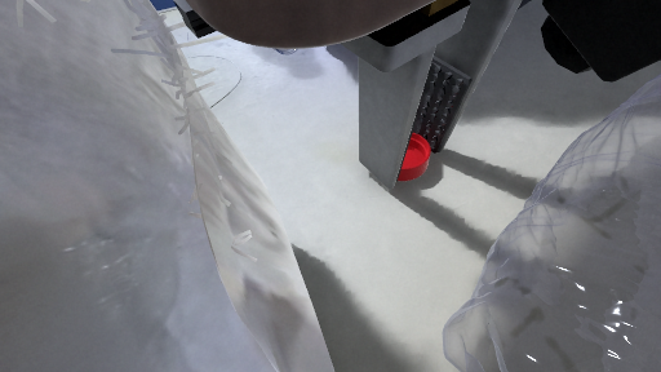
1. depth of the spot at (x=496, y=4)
8.8 cm
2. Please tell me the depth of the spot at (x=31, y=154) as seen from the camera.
10.5 cm
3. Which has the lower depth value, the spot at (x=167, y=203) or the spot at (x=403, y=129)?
The spot at (x=403, y=129)
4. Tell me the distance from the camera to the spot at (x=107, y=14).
6.5 cm
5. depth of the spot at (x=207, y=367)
10.1 cm
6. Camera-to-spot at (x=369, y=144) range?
12.7 cm
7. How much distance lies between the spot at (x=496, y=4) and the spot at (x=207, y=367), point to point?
16.8 cm
